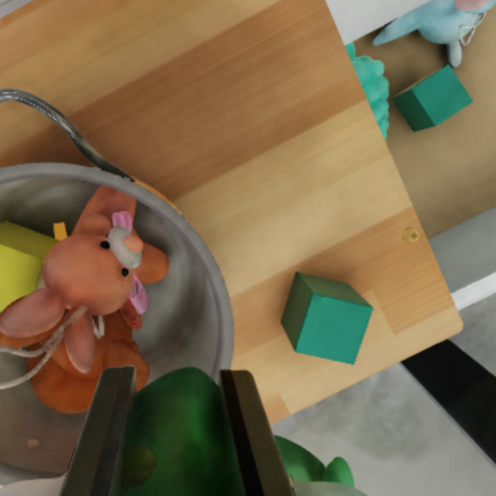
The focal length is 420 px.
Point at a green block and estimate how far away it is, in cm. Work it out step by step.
Position in the image: (432, 108)
Edges: (419, 80), (445, 120)
Apparent size = √((445 - 419)² + (120 - 80)²) = 48 px
True size ≈ 3.1 cm
Distance = focal length × true size / apparent size = 420 × 3.1 / 48 = 27.1 cm
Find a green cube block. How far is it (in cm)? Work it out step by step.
Position in the image: (320, 308)
Edges: (284, 306), (366, 331)
Apparent size = √((366 - 284)² + (331 - 306)²) = 86 px
True size ≈ 4.0 cm
Distance = focal length × true size / apparent size = 420 × 4.0 / 86 = 19.5 cm
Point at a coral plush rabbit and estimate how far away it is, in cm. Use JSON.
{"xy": [70, 269], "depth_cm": 14.9}
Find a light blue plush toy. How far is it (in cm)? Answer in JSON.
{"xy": [453, 26], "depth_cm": 27.3}
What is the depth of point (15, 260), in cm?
17.8
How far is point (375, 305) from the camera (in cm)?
22.1
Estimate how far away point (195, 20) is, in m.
0.195
